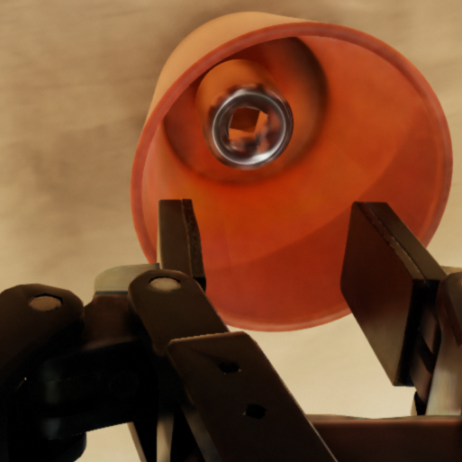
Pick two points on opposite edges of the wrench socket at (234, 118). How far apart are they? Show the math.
Real size ≈ 2.6 cm
Opposite edges: (203, 135), (283, 94)
Size in pixels = √((283 - 203)² + (135 - 94)²) = 90 px
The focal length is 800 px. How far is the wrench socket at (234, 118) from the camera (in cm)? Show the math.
Depth = focal length · real size / size in pixels = 800 · 2.6 / 90 = 23.1 cm
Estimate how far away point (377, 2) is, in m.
0.252
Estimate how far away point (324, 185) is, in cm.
24.9
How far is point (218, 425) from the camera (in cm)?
8.7
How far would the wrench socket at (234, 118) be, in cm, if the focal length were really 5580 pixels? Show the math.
Depth = focal length · real size / size in pixels = 5580 · 2.6 / 90 = 161.2 cm
